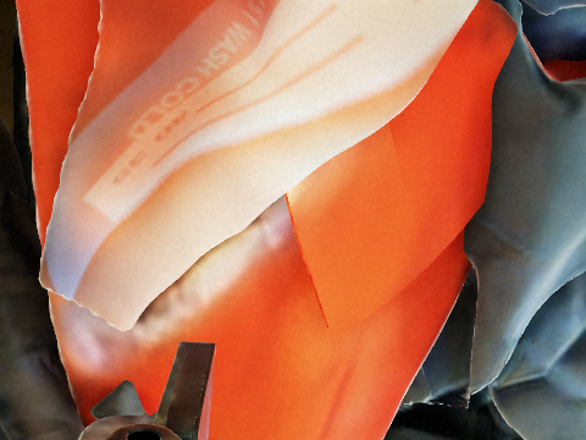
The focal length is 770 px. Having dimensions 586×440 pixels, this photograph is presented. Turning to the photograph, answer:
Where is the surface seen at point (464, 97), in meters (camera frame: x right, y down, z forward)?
(0.060, -0.043, 0.272)

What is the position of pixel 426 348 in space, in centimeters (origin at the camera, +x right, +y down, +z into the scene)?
(5.2, 5.1, 30.3)

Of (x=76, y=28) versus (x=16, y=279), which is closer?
(x=76, y=28)

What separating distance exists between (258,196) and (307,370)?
7.3 cm

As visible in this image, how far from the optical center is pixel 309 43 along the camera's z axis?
227 mm

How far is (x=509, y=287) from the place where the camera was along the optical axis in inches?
10.83

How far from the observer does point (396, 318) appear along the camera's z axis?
0.29 m

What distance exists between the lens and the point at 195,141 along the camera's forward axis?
9.92 inches

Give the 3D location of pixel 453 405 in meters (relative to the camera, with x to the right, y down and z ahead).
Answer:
(0.066, 0.076, 0.317)

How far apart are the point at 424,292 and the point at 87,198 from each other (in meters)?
0.13

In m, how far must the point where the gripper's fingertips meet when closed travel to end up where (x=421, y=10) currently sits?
0.10

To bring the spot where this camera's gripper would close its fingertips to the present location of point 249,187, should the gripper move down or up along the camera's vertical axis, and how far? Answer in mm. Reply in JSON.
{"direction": "up", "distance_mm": 44}

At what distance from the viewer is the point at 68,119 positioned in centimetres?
28.9

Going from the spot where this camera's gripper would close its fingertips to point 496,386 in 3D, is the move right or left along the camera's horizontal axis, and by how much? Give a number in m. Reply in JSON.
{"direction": "right", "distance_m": 0.052}

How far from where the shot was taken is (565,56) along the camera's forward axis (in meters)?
0.34

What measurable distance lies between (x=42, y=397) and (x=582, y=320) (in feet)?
0.68

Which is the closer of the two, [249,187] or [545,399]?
[249,187]

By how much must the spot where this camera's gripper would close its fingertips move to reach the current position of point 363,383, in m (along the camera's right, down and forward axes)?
(0.003, 0.029, 0.130)

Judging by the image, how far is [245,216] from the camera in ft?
0.83

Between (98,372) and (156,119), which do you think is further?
(98,372)

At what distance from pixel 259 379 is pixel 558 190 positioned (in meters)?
0.12

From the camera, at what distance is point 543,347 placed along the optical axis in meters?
0.28

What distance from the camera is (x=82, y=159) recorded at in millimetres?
277

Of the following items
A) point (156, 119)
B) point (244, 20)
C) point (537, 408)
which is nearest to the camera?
point (244, 20)

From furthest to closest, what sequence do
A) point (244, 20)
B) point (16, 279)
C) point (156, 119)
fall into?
point (16, 279) > point (156, 119) > point (244, 20)

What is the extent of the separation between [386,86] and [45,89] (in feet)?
0.46

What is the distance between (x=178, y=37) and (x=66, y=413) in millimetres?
158
